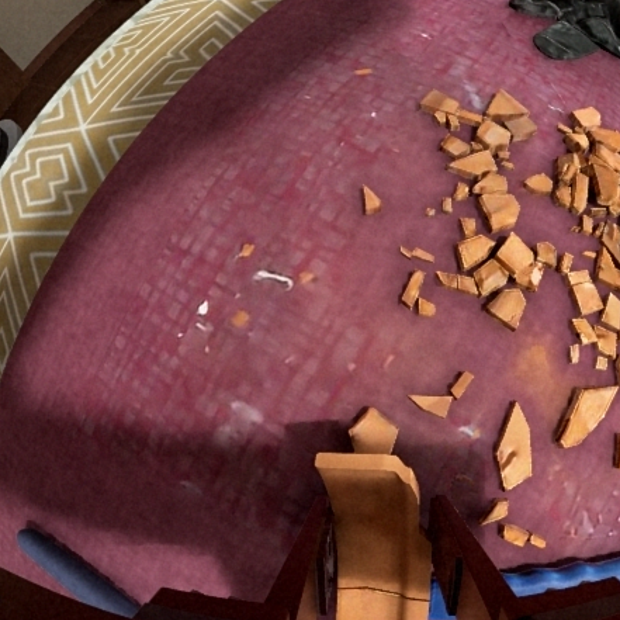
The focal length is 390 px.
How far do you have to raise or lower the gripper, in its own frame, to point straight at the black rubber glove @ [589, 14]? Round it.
up by 30 cm
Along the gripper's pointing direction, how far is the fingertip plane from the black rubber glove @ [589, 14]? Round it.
around 4 cm
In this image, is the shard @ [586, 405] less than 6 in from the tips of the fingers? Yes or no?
yes
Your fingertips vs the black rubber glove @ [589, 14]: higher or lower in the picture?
lower
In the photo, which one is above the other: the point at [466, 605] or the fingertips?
the fingertips
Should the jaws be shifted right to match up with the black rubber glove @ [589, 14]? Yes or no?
yes
